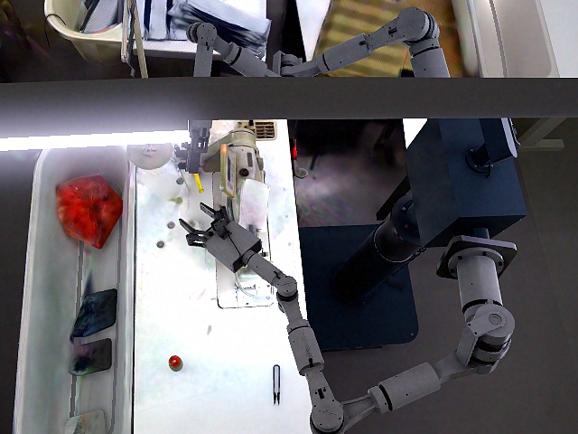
What gripper opening do I need for the dark fabric scrap located at (97, 362)?
Answer: 10 cm.
will need to grip the red plastic bag located at (94, 221), how wide is it
Answer: 23 cm.
For the log: distance between the white paper sheet located at (249, 201) and the red plastic bag located at (94, 221)?
Answer: 66 cm.
